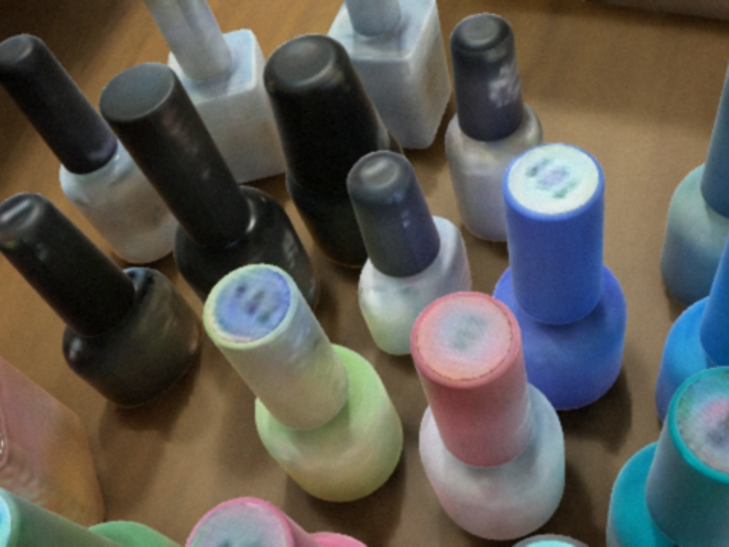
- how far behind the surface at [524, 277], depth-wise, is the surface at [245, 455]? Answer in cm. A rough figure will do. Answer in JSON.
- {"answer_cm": 5}
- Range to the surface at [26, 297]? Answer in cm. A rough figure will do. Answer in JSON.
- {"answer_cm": 26}
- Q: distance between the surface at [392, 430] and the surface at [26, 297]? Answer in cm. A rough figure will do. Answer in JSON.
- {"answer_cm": 14}
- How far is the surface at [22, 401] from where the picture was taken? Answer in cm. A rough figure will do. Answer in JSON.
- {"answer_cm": 19}
